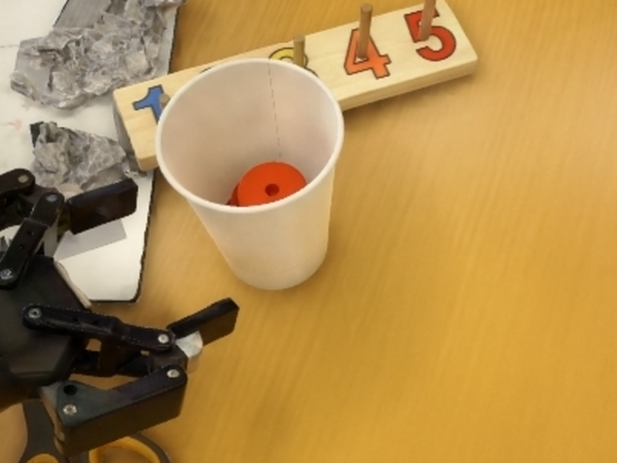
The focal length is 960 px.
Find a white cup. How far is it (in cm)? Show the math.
Location: (258, 97)
Opposite edges: (203, 72), (326, 243)
Size in the image = √((326 − 203)² + (243 − 72)²) = 211 px
Physical size ≈ 11.1 cm
Depth = focal length × physical size / size in the image = 960 × 11.1 / 211 = 50.5 cm
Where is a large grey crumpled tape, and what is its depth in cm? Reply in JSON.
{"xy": [112, 60], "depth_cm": 59.0}
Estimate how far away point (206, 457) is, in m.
0.501
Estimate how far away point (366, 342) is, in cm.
52.5
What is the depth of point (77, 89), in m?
0.592
